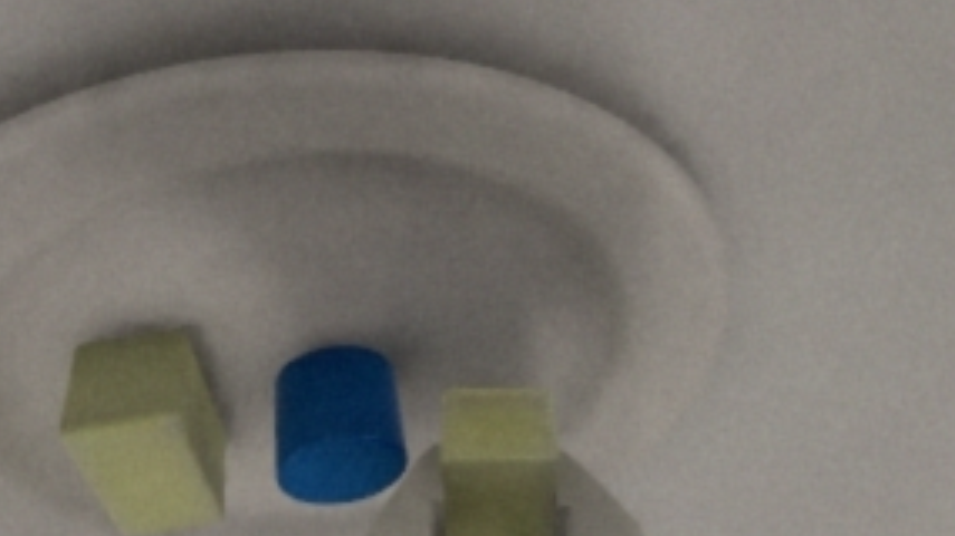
**gripper aperture needed for the blue block near (343, 423)?**
2.5 cm.

